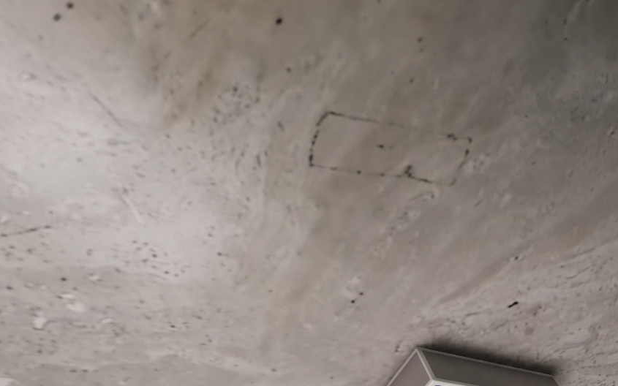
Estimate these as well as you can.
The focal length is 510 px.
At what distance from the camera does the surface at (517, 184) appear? 18.3 cm
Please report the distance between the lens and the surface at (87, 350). 17.9 cm
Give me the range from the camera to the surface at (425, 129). 16.2 cm
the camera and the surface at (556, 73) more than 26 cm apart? No
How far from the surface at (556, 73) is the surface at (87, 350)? 18.4 cm
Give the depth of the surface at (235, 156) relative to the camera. 15.3 cm
